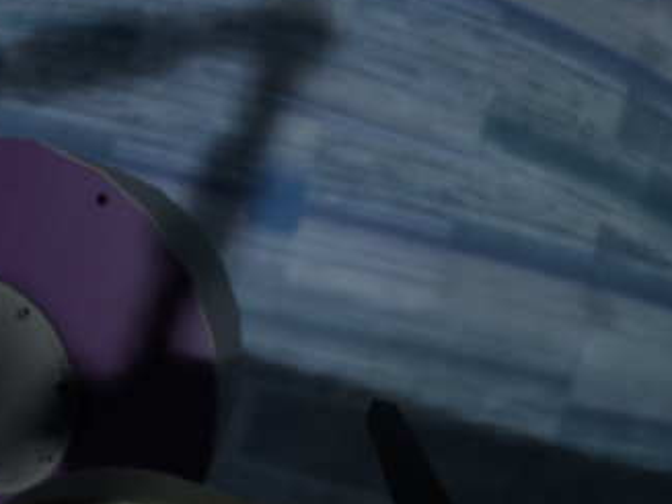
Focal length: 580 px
Next, the distance between pixel (66, 453) and pixel (179, 470).
(A) 0.038 m
(B) 0.241 m
(C) 0.070 m
(D) 0.130 m
=> (D) 0.130 m
Please tell me the depth of pixel (179, 470) as seen from the camera.
(A) 0.348 m
(B) 0.565 m
=> (B) 0.565 m
Measure how far pixel (212, 441) and pixel (171, 435) are from each other.
(A) 0.044 m
(B) 0.161 m
(C) 0.068 m
(D) 0.105 m
=> (A) 0.044 m
Out of pixel (157, 433) and pixel (7, 443), which is closer in?
(A) pixel (7, 443)
(B) pixel (157, 433)
=> (A) pixel (7, 443)
I'd like the distance from the camera to pixel (171, 435).
(A) 1.054 m
(B) 0.564 m
=> (B) 0.564 m
What depth would a depth sensor at the camera report for pixel (66, 453)?
(A) 0.557 m
(B) 1.567 m
(C) 0.934 m
=> (A) 0.557 m
Judging from the image, how far is pixel (157, 433) from pixel (83, 406)?
(A) 0.056 m
(B) 0.086 m
=> (B) 0.086 m
